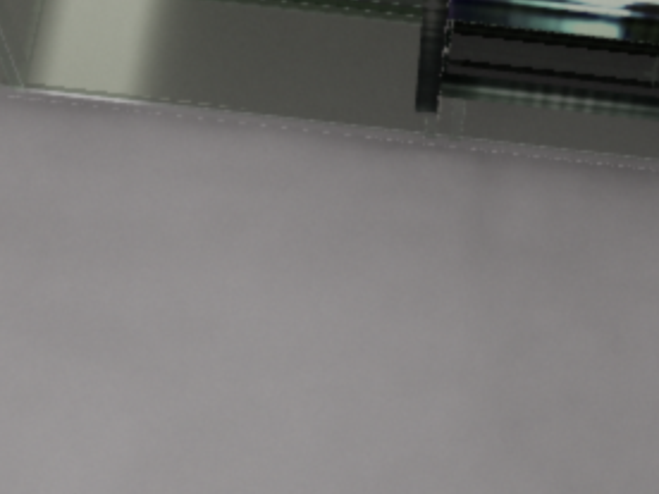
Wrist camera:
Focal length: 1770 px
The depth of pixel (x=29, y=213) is 19.2 cm.
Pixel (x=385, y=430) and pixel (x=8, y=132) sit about 5.3 cm from each other.
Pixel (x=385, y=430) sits 18.2 cm from the camera.
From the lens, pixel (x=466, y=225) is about 19.1 cm away.
